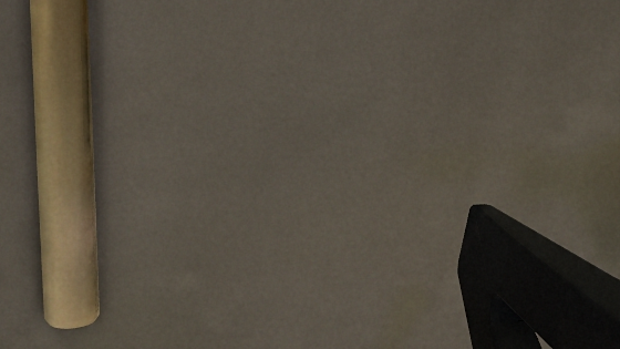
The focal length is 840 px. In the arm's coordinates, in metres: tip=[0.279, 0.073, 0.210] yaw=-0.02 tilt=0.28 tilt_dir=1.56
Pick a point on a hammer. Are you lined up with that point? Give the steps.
Hammer: at (64, 176)
Where the gripper would land: (195, 1)
Offset right in the picture ≈ -0.060 m
Offset up in the picture ≈ -0.078 m
Picture right, in the arm's axes = (cos(yaw), sin(yaw)) = (cos(-0.02), sin(-0.02)) = (1.000, -0.020)
Picture up, in the arm's axes = (-sin(yaw), cos(yaw)) = (0.020, 1.000)
Move = offset right × picture right + offset up × picture up = -0.060 × (1.000, -0.020) + (-0.078) × (0.020, 1.000) = (-0.062, -0.077) m
Goal = tip + move = (0.279, 0.073) + (-0.062, -0.077) = (0.217, -0.004) m
Length of the move = √((-0.062)² + (-0.077)²) = 0.099 m
Lined up (within 0.02 m)? 0.099 ≥ 0.02, so no
